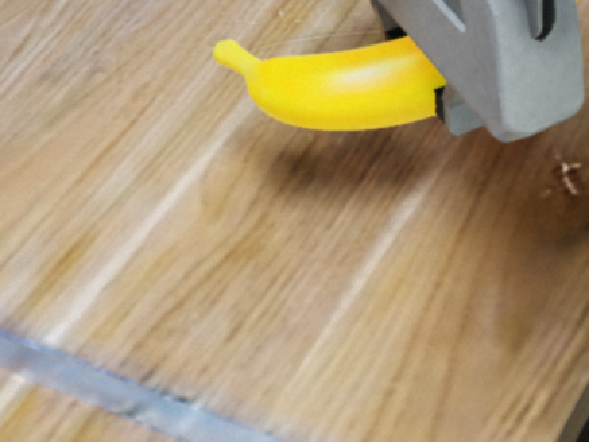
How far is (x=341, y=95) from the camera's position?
0.679 metres

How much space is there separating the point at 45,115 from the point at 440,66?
0.256 meters

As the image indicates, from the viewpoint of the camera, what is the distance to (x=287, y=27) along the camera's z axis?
32.81 inches

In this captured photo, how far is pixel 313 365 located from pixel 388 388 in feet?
0.114

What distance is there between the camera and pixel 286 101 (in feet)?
2.255

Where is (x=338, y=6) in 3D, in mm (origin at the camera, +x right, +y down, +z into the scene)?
(23, -113, 841)

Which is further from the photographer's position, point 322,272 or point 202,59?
point 202,59

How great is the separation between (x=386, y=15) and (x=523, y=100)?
0.453ft

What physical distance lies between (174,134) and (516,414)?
0.787 ft

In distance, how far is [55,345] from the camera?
698mm

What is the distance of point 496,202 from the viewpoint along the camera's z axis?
0.723 metres

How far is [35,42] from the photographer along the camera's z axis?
33.58 inches

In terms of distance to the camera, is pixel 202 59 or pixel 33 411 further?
pixel 202 59

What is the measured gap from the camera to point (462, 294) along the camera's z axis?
0.687 meters

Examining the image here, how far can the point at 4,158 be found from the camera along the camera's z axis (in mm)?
790

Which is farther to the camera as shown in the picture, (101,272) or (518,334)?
(101,272)

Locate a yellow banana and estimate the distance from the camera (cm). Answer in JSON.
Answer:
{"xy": [320, 86], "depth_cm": 68.2}

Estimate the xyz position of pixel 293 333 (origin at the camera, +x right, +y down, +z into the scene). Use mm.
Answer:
(-1, 48, 685)
